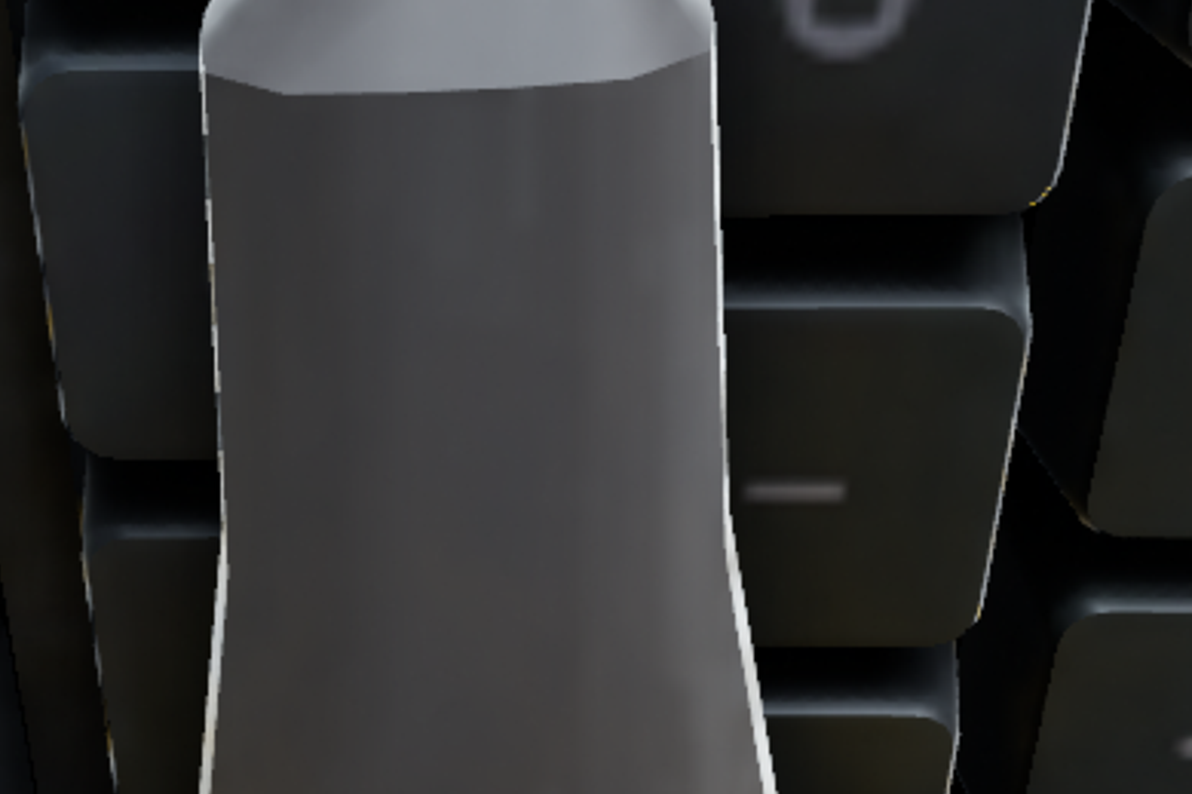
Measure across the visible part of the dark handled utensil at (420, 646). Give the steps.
Actual size: about 1.7 cm
Endpoints: (211, 646), (749, 646)
Size in the image = 749 - 211 = 538 px
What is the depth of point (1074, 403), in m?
0.084
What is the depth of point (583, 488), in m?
0.063
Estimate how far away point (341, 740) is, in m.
0.068
